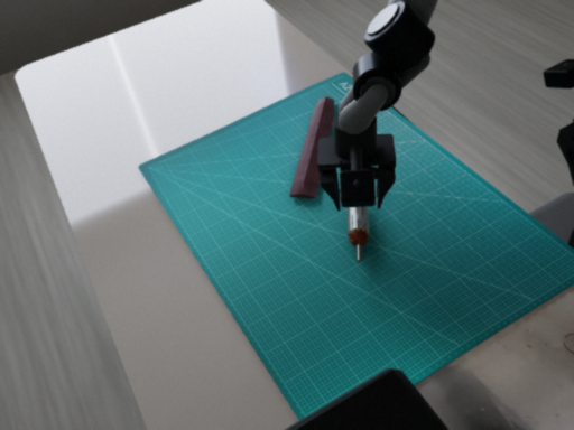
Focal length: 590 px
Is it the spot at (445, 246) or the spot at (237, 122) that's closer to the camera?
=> The spot at (445, 246), I think.
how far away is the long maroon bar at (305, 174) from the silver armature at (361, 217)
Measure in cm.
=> About 14.3 cm, straight-line.
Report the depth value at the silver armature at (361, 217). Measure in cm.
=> Estimated at 87.1 cm.
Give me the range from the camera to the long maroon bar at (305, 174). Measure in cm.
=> 96.7 cm, roughly.
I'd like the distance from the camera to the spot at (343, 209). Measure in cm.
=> Around 92.7 cm.
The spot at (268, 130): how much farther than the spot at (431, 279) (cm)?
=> It's 26.9 cm deeper.
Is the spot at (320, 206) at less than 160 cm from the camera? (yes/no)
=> yes
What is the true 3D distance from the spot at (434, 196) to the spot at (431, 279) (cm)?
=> Roughly 16.1 cm.
